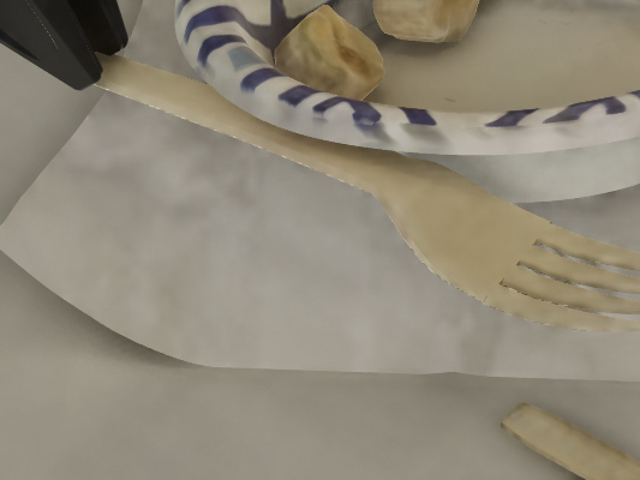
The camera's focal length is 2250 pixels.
<question>If I'm looking through this camera, how far away is the wooden fork seen at (444, 231)? Report lengths in centimeters. Roughly is fine. Tell me briefly.</question>
<answer>The wooden fork seen at (444, 231) sits about 44 cm away.</answer>
<question>What's the distance from my viewpoint to the spot at pixel (185, 349)? Report lengths in centimeters. Roughly is fine. Tell me briefly.</question>
<answer>Estimated at 49 cm.</answer>
<question>How far is the spot at pixel (185, 349) located from the spot at pixel (531, 246)? Report lengths in centimeters. Roughly is fine. Tell me briefly.</question>
<answer>Somewhere around 9 cm.</answer>
<question>Need depth of the spot at pixel (482, 469) from the camera. Report lengths in centimeters. Roughly is fine. Tell me briefly.</question>
<answer>The depth is 47 cm.</answer>
